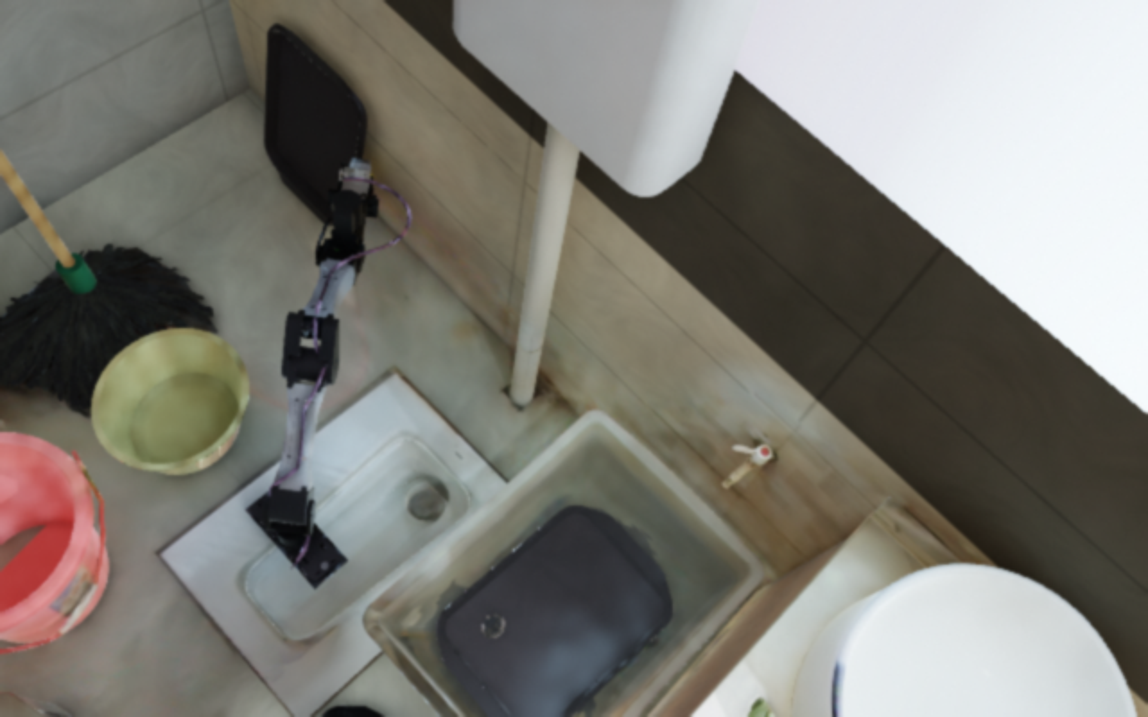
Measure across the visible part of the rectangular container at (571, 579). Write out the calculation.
True span ~ 45.3 cm
Edge pixels: (482, 506), (653, 699)
Span in pixels = sqrt((653 - 482)**2 + (699 - 506)**2) = 258 px
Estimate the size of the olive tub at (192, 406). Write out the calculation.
True span ~ 28.1 cm
Edge pixels: (98, 381), (242, 417)
Span in pixels = sqrt((242 - 98)**2 + (417 - 381)**2) = 148 px
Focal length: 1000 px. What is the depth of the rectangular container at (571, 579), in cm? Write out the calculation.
Distance = focal length * true span / span in pixels = 1000 * 45.3 / 258 = 175.6 cm
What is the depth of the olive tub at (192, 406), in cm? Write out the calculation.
Distance = focal length * true span / span in pixels = 1000 * 28.1 / 148 = 189.9 cm
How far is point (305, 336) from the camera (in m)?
1.813
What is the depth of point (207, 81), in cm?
230.7
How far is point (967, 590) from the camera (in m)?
1.322
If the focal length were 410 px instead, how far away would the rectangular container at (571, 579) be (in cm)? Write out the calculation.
Distance = focal length * true span / span in pixels = 410 * 45.3 / 258 = 72.0 cm
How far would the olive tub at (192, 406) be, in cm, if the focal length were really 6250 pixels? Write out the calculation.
Distance = focal length * true span / span in pixels = 6250 * 28.1 / 148 = 1186.7 cm
